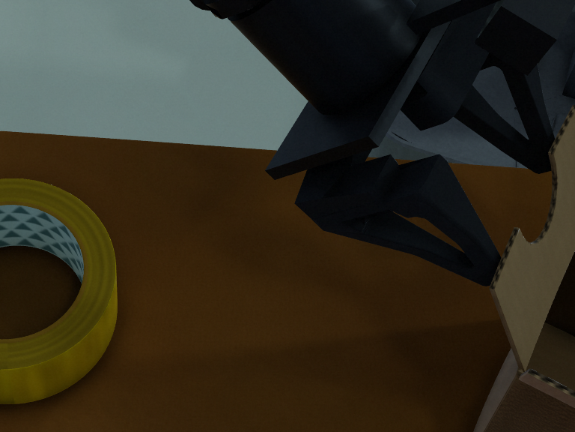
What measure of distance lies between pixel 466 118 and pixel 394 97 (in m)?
0.102

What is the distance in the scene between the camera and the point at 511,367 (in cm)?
62.8

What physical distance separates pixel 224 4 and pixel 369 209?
3.77 inches

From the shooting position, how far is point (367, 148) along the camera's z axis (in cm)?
51.3

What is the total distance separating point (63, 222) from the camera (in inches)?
28.05

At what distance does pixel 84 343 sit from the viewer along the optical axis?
68.6 centimetres

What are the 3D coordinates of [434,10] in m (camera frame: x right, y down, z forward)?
(0.053, -0.074, 0.503)

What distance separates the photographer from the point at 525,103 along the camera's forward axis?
586mm

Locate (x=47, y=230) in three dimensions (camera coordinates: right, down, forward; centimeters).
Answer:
(-12.6, 0.8, 73.1)

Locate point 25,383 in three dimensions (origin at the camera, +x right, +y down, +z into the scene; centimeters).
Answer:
(-13.0, 8.3, 68.7)

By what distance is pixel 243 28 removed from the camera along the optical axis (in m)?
0.533

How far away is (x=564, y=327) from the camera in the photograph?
29.47 inches

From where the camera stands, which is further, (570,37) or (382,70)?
(570,37)

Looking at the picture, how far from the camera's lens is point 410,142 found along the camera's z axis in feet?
4.692

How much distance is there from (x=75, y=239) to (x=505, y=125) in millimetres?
233

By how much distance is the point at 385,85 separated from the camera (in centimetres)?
52.9

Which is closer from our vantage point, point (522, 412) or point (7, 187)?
point (522, 412)

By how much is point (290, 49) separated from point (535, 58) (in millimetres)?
98

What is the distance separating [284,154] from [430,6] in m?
0.088

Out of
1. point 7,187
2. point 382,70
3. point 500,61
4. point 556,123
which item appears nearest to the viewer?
point 382,70

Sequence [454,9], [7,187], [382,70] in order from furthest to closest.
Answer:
1. [7,187]
2. [382,70]
3. [454,9]

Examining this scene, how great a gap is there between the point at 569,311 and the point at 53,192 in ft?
0.911

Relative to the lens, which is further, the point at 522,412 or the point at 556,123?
the point at 556,123
